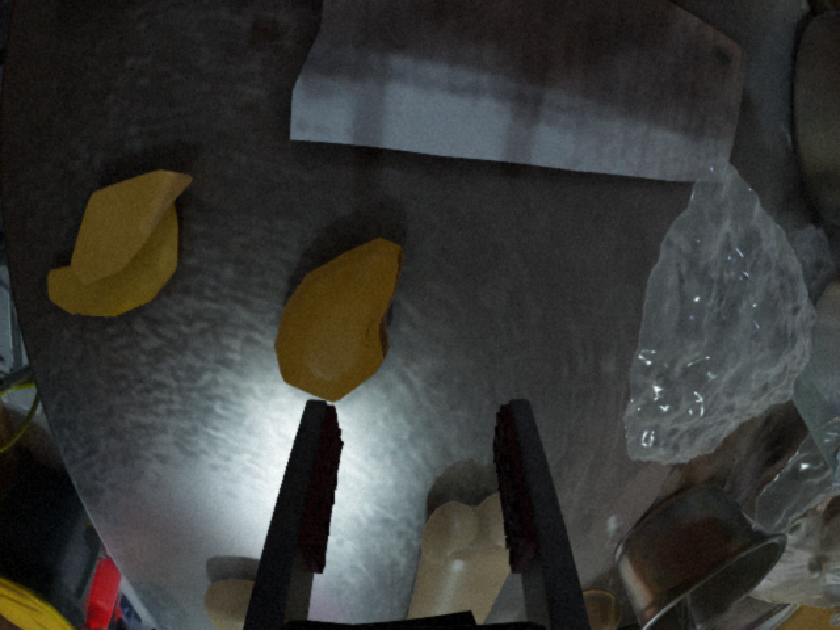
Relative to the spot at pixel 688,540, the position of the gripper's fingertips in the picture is higher.
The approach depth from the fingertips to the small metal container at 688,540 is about 25 mm.
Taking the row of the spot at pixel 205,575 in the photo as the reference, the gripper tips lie above it.
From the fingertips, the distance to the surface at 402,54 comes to 113 mm.
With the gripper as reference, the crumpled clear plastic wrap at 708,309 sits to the right.
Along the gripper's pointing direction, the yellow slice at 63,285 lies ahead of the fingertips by 41 mm.
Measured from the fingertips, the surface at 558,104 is 118 mm away.
